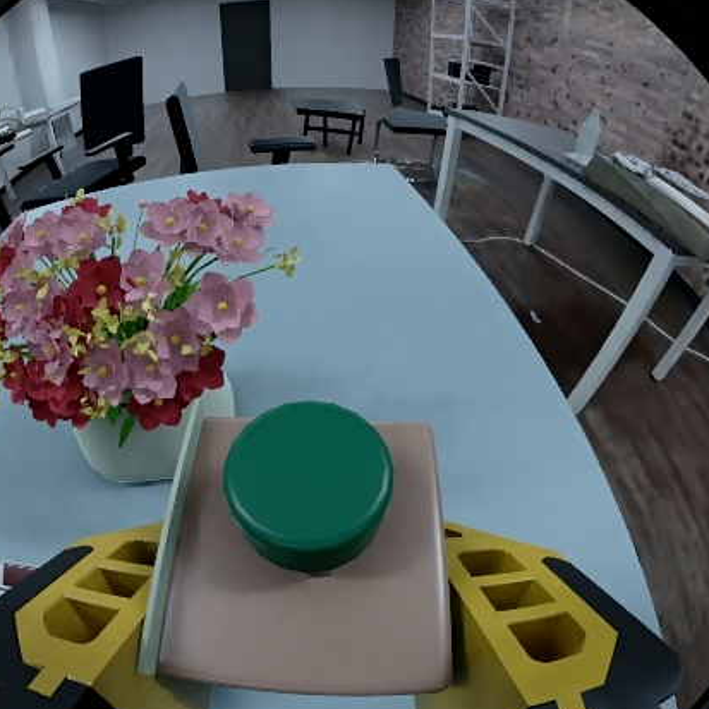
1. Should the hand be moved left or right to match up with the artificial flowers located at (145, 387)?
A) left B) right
A
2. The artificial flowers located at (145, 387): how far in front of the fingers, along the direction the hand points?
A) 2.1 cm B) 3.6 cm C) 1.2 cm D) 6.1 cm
D
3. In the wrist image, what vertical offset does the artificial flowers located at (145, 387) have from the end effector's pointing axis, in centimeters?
Up: 0.9 cm
